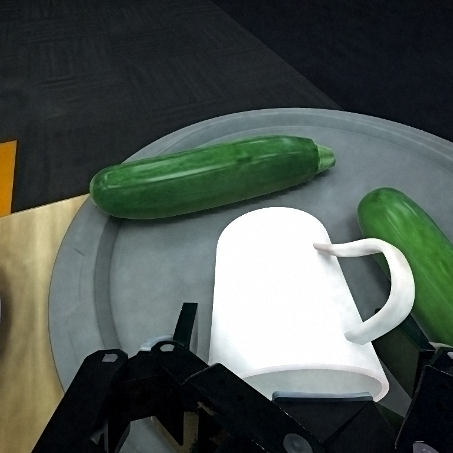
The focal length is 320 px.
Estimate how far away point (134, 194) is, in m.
0.209
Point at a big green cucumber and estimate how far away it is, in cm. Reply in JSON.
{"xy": [122, 196], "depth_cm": 20.8}
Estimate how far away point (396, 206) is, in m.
0.193
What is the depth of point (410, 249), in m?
0.177
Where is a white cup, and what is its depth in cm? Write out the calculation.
Pixel: (286, 312)
Edges: (213, 299), (409, 313)
Size in the image = sqrt((409 - 213)^2 + (313 - 299)^2) = 196 px
Physical size: about 7.6 cm
Distance = focal length * physical size / size in the image = 320 * 7.6 / 196 = 12.4 cm
